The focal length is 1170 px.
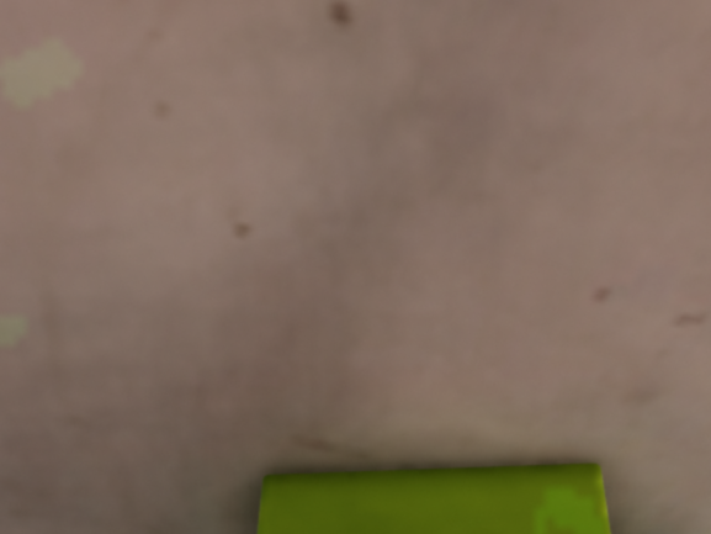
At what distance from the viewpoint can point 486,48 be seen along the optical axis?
0.254 feet

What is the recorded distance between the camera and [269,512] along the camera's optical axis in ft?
0.340

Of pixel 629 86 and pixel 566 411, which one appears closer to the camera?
pixel 629 86

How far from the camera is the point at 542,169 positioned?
84 mm

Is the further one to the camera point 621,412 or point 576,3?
point 621,412

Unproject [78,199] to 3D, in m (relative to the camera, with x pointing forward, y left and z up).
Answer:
(0.087, 0.021, 0.005)

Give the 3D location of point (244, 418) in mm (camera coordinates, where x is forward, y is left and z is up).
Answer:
(102, 10, -13)

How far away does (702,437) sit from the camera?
10.2 cm

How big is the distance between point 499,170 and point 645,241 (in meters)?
0.013

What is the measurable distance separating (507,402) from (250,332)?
0.023m

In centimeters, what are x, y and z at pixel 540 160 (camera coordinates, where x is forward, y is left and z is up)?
(8.3, -1.3, 0.8)

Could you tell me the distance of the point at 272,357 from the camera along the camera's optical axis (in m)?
0.097

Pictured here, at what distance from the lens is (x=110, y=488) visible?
0.109 metres

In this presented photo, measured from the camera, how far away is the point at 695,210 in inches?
3.37

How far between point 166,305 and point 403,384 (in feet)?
0.069

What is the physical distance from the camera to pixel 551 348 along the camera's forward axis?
95 mm

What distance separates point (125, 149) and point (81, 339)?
2.0 centimetres

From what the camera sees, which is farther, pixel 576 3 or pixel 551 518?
pixel 551 518

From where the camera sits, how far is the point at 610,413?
100mm
